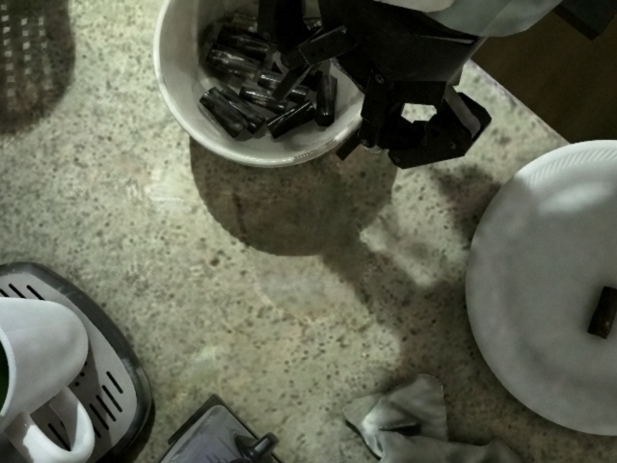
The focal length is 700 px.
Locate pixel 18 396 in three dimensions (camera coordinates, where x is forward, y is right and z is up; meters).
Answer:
(0.373, -0.155, -0.088)

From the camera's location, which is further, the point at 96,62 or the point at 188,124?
the point at 96,62

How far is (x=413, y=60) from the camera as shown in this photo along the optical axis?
0.966 ft

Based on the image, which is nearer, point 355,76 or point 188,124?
point 355,76

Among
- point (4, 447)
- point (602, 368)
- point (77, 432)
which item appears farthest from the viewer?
point (602, 368)

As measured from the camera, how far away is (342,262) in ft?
1.764

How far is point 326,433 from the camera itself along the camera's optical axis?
530mm

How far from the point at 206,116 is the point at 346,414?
9.65 inches

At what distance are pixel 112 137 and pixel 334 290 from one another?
0.687 ft

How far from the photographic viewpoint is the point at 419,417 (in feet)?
1.705

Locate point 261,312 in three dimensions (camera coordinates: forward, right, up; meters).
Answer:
(0.535, -0.036, -0.062)

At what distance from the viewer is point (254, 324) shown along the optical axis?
21.03 inches

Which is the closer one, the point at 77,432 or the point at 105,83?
the point at 77,432

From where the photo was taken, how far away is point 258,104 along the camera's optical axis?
1.732 ft

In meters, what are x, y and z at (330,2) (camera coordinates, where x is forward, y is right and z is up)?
(0.334, 0.010, 0.110)

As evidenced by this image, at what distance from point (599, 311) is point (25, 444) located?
1.325ft

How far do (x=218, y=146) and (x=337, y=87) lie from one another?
4.46 inches

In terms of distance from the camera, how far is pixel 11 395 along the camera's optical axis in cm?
36.3

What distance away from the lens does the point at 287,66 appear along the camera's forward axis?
0.390m

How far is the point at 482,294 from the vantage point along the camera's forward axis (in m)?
0.517

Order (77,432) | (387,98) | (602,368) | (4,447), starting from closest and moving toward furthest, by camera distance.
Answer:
(387,98) < (77,432) < (4,447) < (602,368)

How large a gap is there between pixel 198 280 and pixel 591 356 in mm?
307

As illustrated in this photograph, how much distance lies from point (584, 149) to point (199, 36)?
0.992 feet
